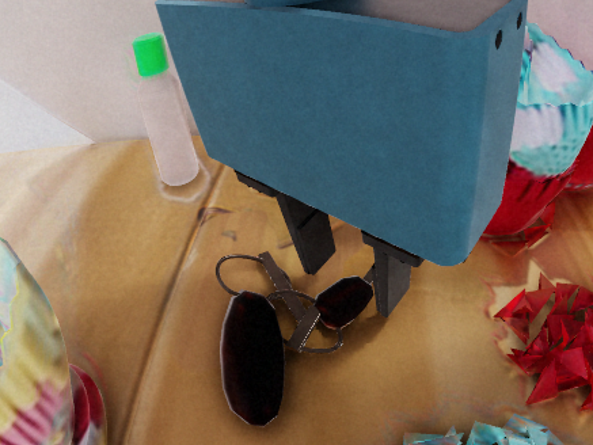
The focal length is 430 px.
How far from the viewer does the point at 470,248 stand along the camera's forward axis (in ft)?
0.456

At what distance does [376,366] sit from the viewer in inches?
8.56

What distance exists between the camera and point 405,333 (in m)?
0.232

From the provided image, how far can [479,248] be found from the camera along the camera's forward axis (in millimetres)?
273

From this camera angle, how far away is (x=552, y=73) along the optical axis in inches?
8.96

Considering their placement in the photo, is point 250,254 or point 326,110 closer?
point 326,110

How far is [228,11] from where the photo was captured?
0.422 feet

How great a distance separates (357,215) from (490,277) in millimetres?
146

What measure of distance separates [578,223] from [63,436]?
36.1 cm

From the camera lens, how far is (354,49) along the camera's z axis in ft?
0.342

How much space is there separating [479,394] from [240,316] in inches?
5.35

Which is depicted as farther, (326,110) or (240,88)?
(240,88)

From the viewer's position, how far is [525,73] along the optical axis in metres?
0.230

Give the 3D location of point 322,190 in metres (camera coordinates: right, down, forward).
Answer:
(0.010, -0.012, 0.161)

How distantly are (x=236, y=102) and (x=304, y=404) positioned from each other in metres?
0.148

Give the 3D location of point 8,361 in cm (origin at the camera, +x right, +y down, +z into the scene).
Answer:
(-11.7, 5.5, 14.1)

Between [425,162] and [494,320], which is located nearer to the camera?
[425,162]
